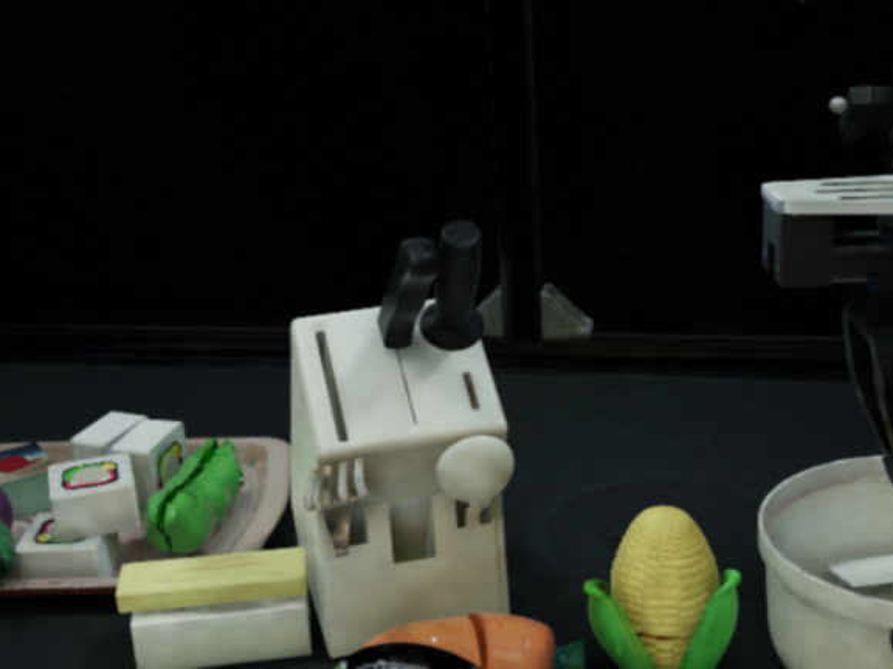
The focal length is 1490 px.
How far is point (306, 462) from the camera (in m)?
0.58
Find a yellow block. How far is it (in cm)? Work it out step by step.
Position in the image: (177, 584)
Opposite edges: (116, 589), (306, 570)
Apparent span = sqrt((306 - 116)**2 + (589 - 570)**2) = 191 px
Actual span ~ 7.6 cm
Depth = focal length * actual span / apparent span = 1490 * 7.6 / 191 = 59.3 cm
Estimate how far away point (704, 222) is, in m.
0.82
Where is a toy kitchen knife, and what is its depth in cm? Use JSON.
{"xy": [394, 324], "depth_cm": 54.9}
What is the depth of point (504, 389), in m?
0.83
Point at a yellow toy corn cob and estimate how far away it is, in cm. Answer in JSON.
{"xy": [673, 649], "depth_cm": 52.9}
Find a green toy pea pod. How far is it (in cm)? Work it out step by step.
Position in the image: (193, 505)
Opposite edges: (186, 482), (224, 515)
Apparent span = sqrt((224 - 186)**2 + (515 - 482)**2) = 50 px
Actual span ~ 2.3 cm
Depth = focal length * actual span / apparent span = 1490 * 2.3 / 50 = 68.5 cm
